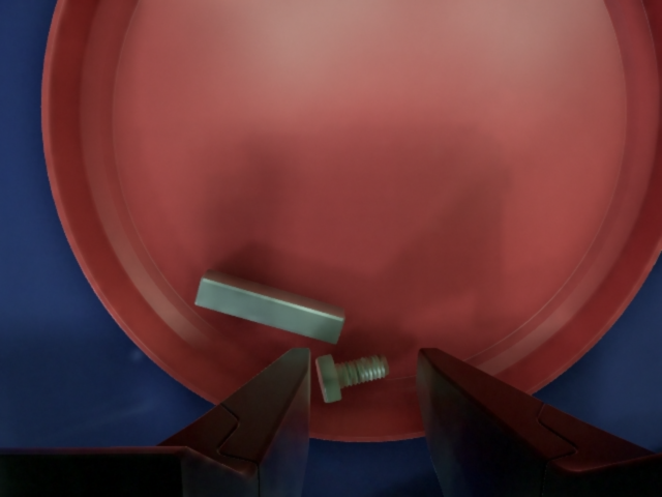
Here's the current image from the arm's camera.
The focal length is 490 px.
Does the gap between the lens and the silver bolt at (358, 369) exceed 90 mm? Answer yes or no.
yes
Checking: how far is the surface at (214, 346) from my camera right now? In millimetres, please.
Roughly 115 mm from the viewpoint.
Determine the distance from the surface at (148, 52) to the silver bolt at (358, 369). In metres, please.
Straight line: 0.082 m.
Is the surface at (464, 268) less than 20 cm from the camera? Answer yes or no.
yes
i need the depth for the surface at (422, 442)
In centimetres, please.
That's 12.8 cm.
